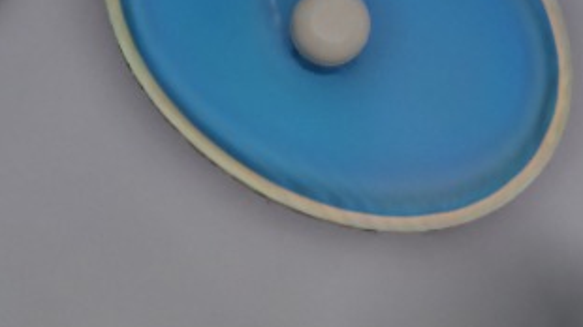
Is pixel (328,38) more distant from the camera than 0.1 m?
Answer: Yes.
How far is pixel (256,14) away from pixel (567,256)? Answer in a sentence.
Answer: A straight line from pixel (256,14) to pixel (567,256) would be 0.067 m long.
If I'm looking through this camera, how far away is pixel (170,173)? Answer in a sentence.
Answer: Pixel (170,173) sits 0.198 m from the camera.
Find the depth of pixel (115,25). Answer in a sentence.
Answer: In camera coordinates, pixel (115,25) has a depth of 0.195 m.
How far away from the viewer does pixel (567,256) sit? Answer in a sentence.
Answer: The distance between the lens and pixel (567,256) is 0.203 m.
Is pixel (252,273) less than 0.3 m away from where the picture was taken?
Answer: Yes.
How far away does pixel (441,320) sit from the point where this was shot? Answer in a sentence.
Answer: The distance between the lens and pixel (441,320) is 0.200 m.
